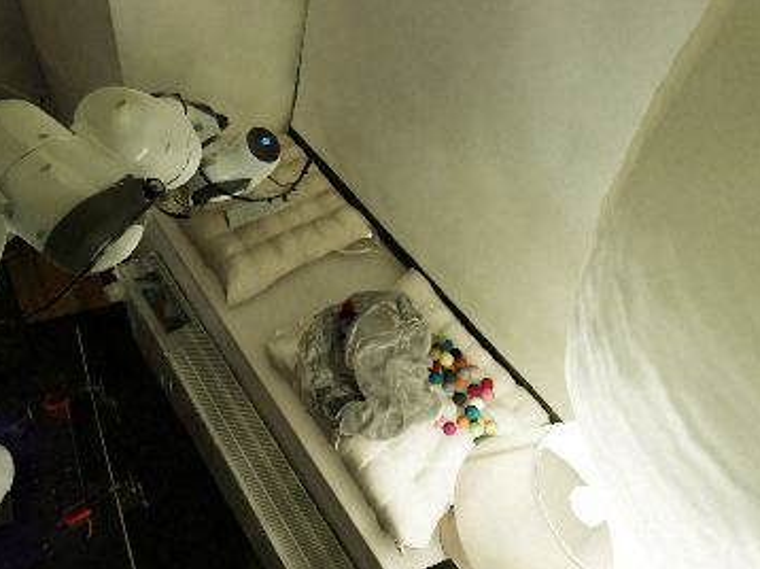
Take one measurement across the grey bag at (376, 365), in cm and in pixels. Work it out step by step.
Actual span ~ 24.2 cm
Endpoints: (306, 379), (428, 355)
Span in pixels = sqrt((428 - 306)**2 + (379 - 355)**2) = 124 px
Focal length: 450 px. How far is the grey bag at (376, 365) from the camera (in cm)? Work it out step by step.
Depth = focal length * actual span / span in pixels = 450 * 24.2 / 124 = 87.8 cm
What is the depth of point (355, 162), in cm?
117.0
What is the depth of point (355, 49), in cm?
100.8
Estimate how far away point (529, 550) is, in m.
0.56
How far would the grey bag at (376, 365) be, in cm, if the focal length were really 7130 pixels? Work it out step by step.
Depth = focal length * actual span / span in pixels = 7130 * 24.2 / 124 = 1391.5 cm
